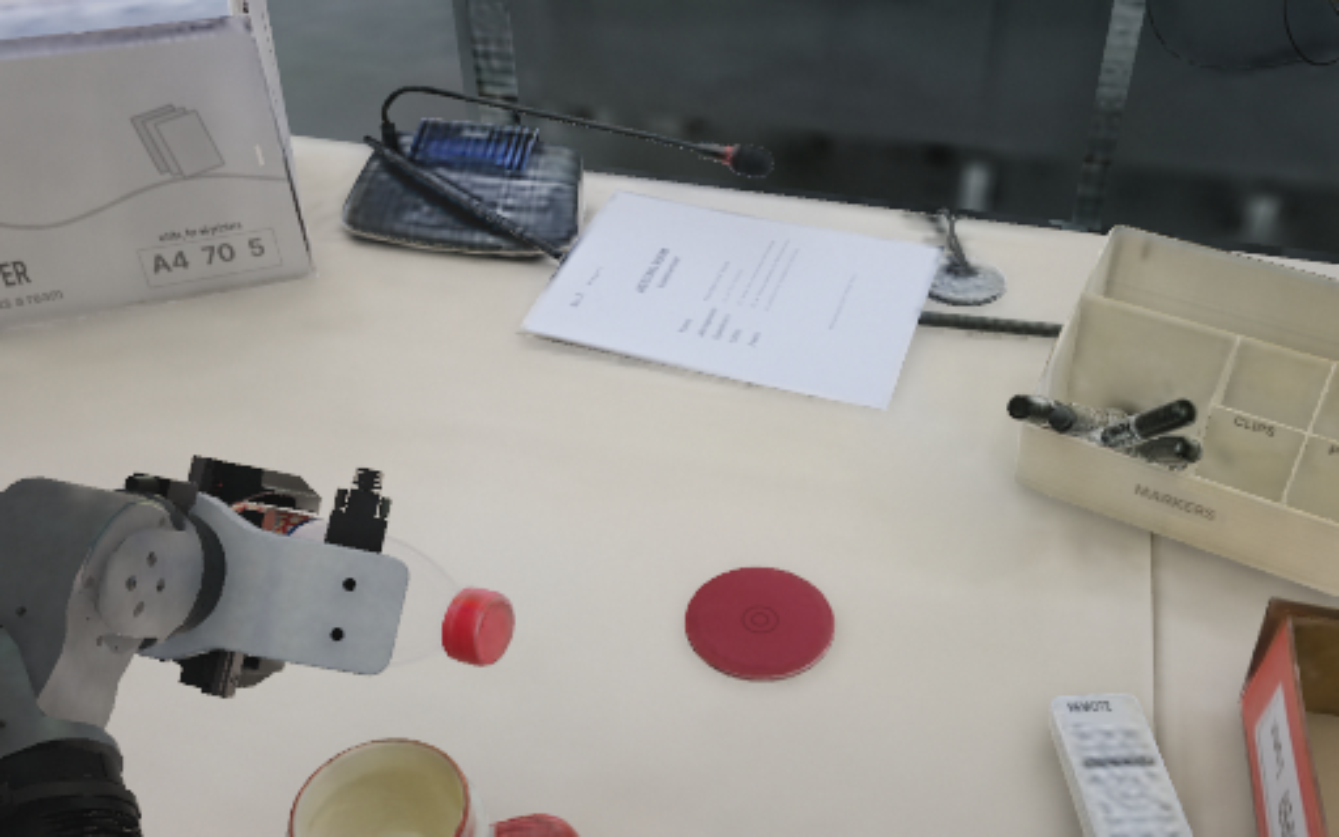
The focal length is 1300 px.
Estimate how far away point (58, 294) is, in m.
1.037
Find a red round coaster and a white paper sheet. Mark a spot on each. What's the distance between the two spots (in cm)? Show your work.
Red round coaster: at (775, 647), depth: about 76.0 cm
White paper sheet: at (686, 262), depth: about 106.5 cm
Offset across the image: about 26.6 cm
Depth offset = 106.5 - 76.0 = 30.5 cm
Total distance = sqrt(offset across the image^2 + depth offset^2) = sqrt(26.6^2 + 30.5^2) = 40.5 cm
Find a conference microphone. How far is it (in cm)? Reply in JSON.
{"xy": [461, 158], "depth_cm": 115.0}
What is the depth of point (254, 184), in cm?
103.4
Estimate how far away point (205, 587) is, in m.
0.493
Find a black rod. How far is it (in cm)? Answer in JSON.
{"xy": [995, 325], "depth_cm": 100.3}
